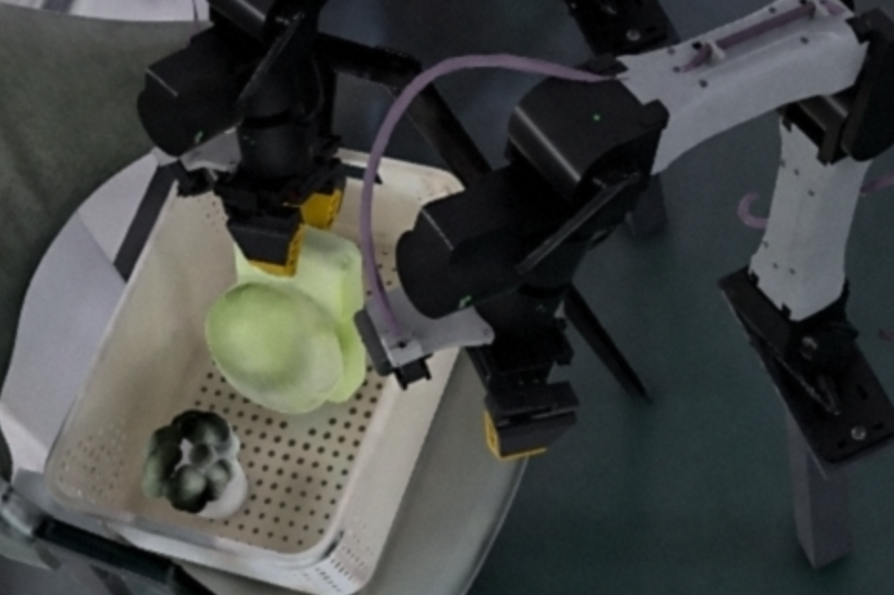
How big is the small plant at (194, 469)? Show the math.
Real span: about 8.8 cm
Edges: (194, 408), (194, 513)
Span in the image = 513 - 408 = 105 px
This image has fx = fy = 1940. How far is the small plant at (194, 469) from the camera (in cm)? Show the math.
Depth = focal length * real span / span in the image = 1940 * 8.8 / 105 = 162.6 cm
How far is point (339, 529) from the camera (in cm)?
151.5
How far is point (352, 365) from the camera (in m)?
1.68
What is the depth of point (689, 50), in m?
1.21
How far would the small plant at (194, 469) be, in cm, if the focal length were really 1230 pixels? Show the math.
Depth = focal length * real span / span in the image = 1230 * 8.8 / 105 = 103.1 cm
